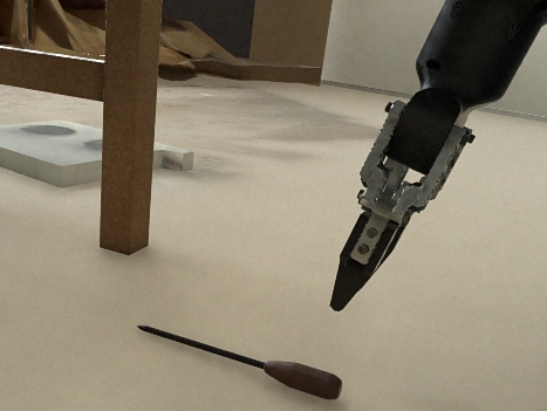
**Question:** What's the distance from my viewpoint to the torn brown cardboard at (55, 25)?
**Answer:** The torn brown cardboard at (55, 25) is at a depth of 170.6 centimeters.

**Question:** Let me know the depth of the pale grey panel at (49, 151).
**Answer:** From the lens, the pale grey panel at (49, 151) is about 80.3 centimeters away.

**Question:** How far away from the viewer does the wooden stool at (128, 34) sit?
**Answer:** Measured from the camera, the wooden stool at (128, 34) is 50.2 centimeters away.

